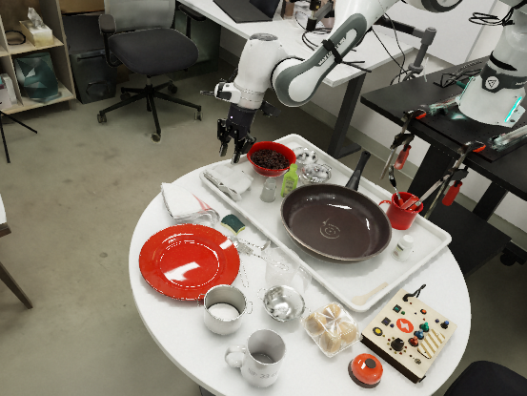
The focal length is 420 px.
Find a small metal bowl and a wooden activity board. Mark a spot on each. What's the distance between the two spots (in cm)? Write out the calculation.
Small metal bowl: pixel (276, 303), depth: about 102.3 cm
Wooden activity board: pixel (403, 324), depth: about 98.7 cm
Offset across the image: about 29.4 cm
Depth offset = 102.3 - 98.7 = 3.6 cm
Total distance = sqrt(offset across the image^2 + depth offset^2) = sqrt(29.4^2 + 3.6^2) = 29.6 cm
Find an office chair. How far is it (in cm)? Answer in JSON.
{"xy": [140, 50], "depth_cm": 250.1}
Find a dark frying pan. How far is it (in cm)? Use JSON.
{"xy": [317, 231], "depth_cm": 121.5}
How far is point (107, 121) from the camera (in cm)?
289.8
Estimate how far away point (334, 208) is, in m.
1.296
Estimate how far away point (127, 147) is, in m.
2.703
